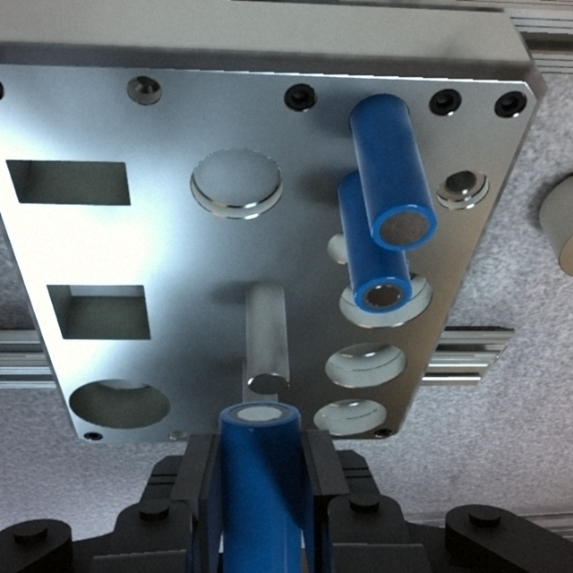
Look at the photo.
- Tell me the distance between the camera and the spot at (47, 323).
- 28.7 centimetres
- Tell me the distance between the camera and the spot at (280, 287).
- 27.5 centimetres
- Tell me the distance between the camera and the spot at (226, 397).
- 34.2 centimetres
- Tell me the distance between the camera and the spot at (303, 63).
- 20.0 centimetres
